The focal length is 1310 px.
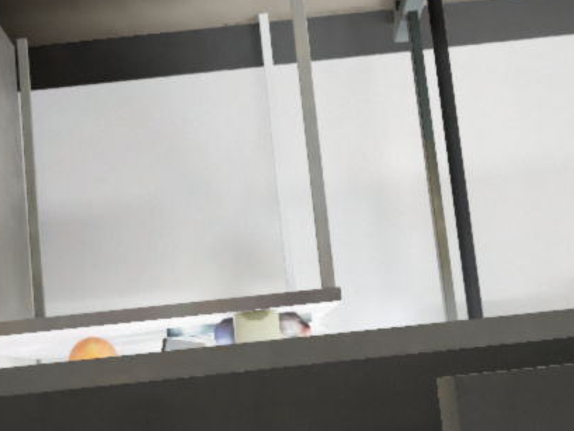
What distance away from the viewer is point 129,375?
105.9 cm

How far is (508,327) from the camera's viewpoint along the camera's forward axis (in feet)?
3.485

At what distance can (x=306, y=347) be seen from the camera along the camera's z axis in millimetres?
1061

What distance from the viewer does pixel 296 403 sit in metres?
0.674

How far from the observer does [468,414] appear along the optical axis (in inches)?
22.03

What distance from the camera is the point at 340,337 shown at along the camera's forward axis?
1.062 m
